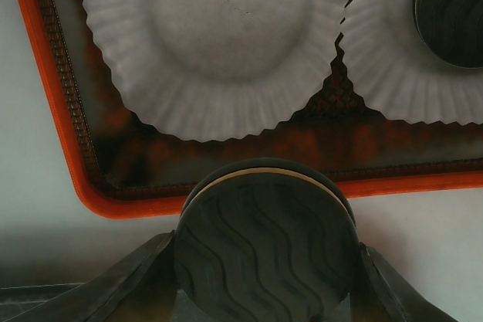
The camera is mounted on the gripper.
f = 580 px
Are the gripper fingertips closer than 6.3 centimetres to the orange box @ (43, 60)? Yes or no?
No
